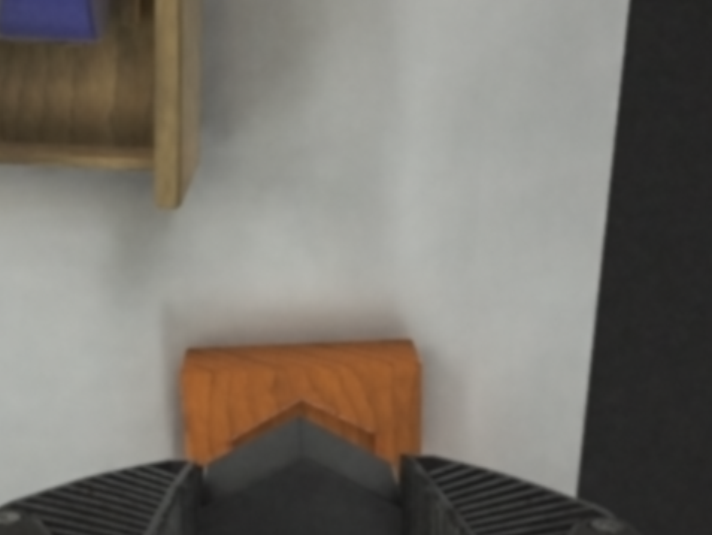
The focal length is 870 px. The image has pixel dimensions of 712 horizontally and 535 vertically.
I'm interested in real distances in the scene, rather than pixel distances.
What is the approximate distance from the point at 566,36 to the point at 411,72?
4.1 centimetres

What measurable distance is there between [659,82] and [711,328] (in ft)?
0.717

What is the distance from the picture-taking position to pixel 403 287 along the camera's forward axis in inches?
9.86

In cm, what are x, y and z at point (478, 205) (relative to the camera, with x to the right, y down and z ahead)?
(3.3, -1.7, 24.5)

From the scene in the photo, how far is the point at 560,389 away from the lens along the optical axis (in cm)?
26.4

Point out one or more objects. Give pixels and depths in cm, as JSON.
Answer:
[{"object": "black hexagon", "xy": [272, 513], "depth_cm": 16.7}]

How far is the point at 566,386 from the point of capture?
0.264 meters

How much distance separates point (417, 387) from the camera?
0.787 feet

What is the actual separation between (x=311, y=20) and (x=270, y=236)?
0.193 ft

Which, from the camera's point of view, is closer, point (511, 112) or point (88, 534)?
point (88, 534)

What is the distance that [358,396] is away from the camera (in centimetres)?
23.9

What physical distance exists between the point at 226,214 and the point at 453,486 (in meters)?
0.110

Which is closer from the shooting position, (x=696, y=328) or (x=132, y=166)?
(x=132, y=166)

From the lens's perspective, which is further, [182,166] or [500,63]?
[500,63]

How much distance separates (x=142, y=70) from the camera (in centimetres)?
21.3

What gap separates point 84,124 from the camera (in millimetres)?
215

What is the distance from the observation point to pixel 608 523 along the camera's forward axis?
0.455 feet

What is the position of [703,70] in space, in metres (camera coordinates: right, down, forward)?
(0.270, -0.153, 0.713)
